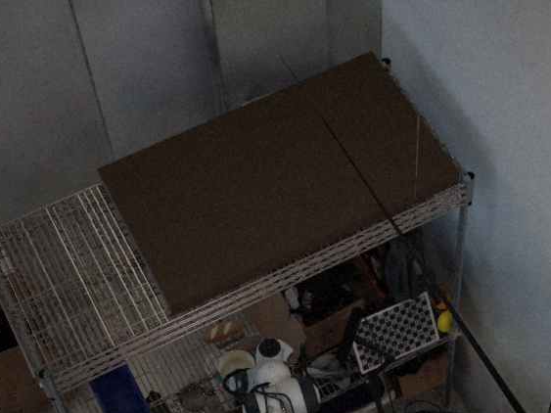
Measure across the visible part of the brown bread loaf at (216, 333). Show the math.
True size: about 13.8 cm
Opposite edges: (203, 340), (239, 322)
Apparent size = sqrt((239 - 203)^2 + (340 - 322)^2) = 40 px
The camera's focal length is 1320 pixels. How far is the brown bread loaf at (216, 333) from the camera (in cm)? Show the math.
Distance from the camera = focal length * true size / apparent size = 1320 * 13.8 / 40 = 455.4 cm
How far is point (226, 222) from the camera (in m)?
3.72
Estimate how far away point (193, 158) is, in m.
3.85
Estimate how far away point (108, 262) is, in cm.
373.5
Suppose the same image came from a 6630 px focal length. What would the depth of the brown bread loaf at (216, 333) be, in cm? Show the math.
Distance from the camera = focal length * true size / apparent size = 6630 * 13.8 / 40 = 2287.3 cm
